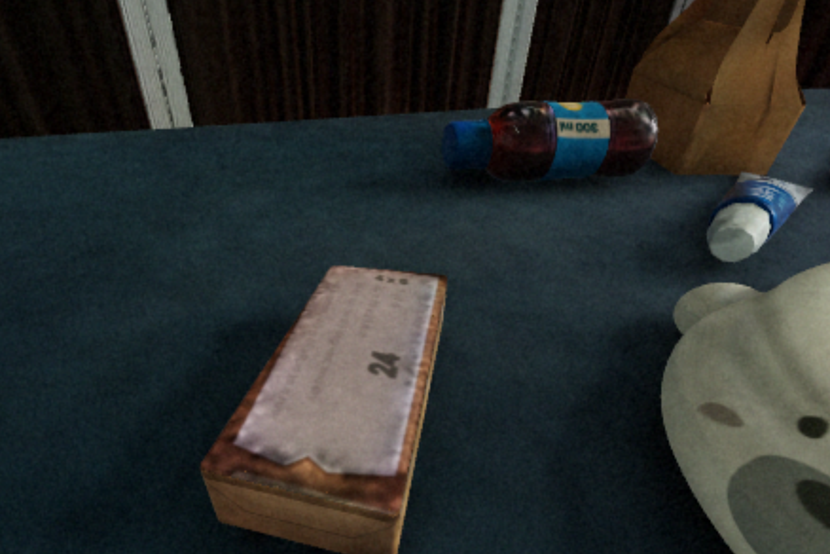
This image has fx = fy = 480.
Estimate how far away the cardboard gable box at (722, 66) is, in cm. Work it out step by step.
Real size ≈ 12.7 cm
Edges: (638, 64), (795, 69)
Size in pixels = √((795 − 638)² + (69 − 64)²) = 157 px
Distance = focal length × real size / size in pixels = 480 × 12.7 / 157 = 38.8 cm
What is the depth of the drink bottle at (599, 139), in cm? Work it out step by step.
Real size ≈ 12.6 cm
Edges: (493, 142), (657, 138)
Size in pixels = √((657 − 493)² + (142 − 138)²) = 164 px
Distance = focal length × real size / size in pixels = 480 × 12.6 / 164 = 36.9 cm
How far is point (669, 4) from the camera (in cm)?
108.0
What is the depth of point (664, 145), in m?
0.415
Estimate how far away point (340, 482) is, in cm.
12.5
